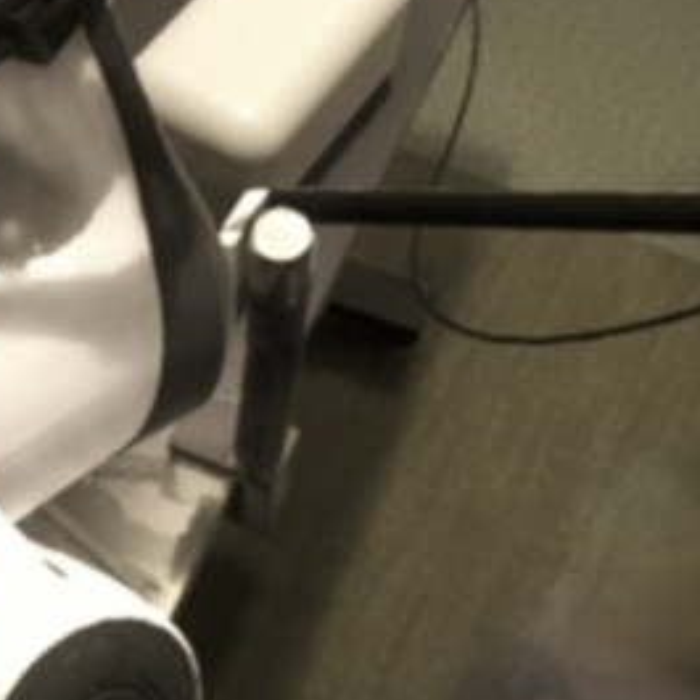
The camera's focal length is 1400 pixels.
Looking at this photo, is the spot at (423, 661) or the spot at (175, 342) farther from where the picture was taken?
The spot at (423, 661)

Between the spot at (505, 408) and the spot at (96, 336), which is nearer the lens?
The spot at (96, 336)

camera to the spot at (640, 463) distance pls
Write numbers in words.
One hundred seventy-nine centimetres

